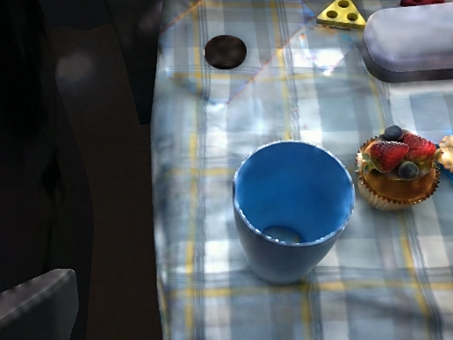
Tell me if the dark brown disc at [229, 54] would slide into a 2.3 cm opening without touching the sides. (Y/N) N
What's the grasp width for the strawberry cupcake at [395, 154] in centimetres? Just the number. 6.8
How wide does the blue cup at [284, 176] measure in centimetres? Just the number. 7.3
How far is the yellow triangle block at [349, 12] from where the picture was taken in centimetres? Just the number. 52.1
